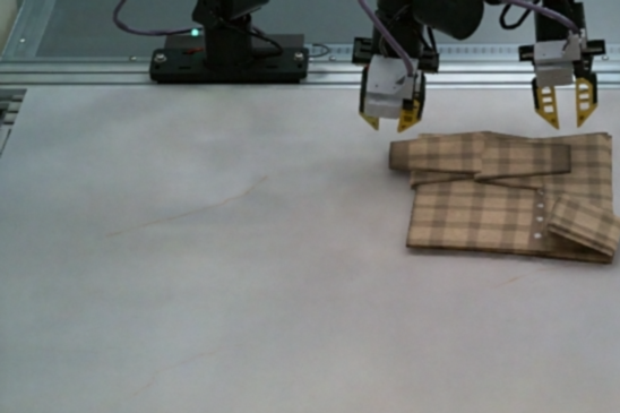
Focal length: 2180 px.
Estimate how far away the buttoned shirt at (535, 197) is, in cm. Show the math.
Real size: about 22.4 cm
Edges: (415, 196), (613, 198)
Apparent size = sqrt((613 - 415)^2 + (198 - 196)^2) = 198 px
Distance from the camera = focal length * real size / apparent size = 2180 * 22.4 / 198 = 246.6 cm
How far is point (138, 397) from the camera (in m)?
2.168
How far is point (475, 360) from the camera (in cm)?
221.8
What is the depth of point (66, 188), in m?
2.523
